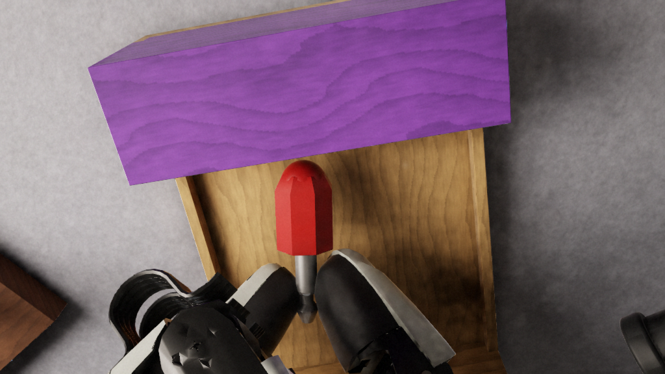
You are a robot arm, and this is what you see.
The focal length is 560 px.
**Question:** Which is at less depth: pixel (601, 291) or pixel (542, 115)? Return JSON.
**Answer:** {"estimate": "pixel (542, 115)"}

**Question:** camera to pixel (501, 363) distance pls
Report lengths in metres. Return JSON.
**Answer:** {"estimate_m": 0.21}

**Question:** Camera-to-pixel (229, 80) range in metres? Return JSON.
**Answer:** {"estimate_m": 0.14}

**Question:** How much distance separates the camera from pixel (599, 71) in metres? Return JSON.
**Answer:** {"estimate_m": 0.19}

